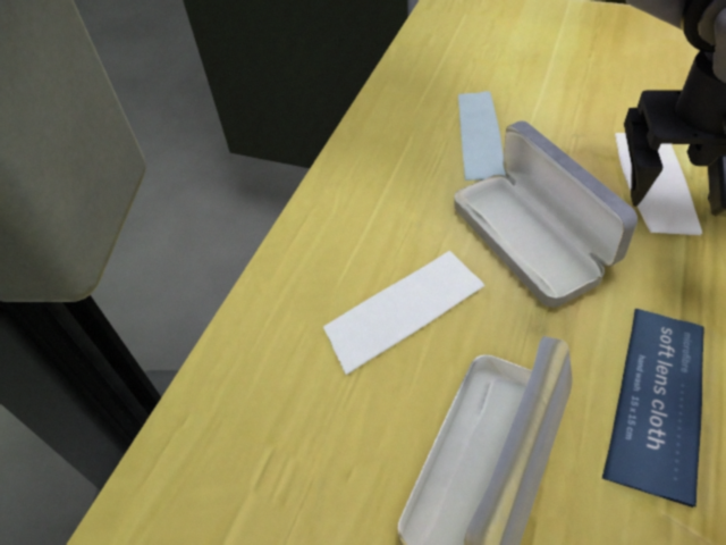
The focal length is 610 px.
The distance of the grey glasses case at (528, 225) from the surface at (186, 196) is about 136.5 centimetres.
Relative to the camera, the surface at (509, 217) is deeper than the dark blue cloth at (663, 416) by 14.4 centimetres.
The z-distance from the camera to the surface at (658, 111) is 50.4 centimetres.
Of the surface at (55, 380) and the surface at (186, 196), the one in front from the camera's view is the surface at (55, 380).
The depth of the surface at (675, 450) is 43.9 centimetres.
